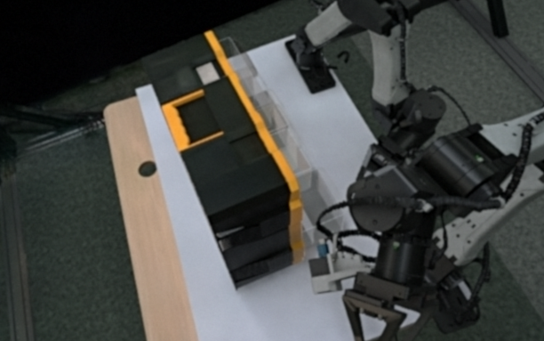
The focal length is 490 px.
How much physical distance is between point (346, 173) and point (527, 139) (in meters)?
0.551

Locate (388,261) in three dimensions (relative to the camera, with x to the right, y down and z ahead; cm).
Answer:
(13.2, 10.6, 58.8)

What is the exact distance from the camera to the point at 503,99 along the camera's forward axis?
75.57 inches

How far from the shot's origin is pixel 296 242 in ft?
2.970

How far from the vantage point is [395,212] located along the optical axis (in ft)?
1.704

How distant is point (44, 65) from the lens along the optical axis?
1948mm

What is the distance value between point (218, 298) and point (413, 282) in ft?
1.632

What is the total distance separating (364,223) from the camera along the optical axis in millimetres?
537

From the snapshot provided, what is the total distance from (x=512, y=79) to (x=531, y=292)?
32.90 inches

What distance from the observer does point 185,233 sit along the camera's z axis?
3.483 feet

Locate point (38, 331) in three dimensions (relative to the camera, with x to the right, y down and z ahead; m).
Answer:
(-0.776, 0.535, 1.540)

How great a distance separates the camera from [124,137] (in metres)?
1.248

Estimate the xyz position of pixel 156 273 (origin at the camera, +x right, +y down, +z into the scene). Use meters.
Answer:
(-0.255, 0.224, 1.038)

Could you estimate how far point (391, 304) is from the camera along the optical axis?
0.657 meters

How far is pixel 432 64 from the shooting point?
2039 mm
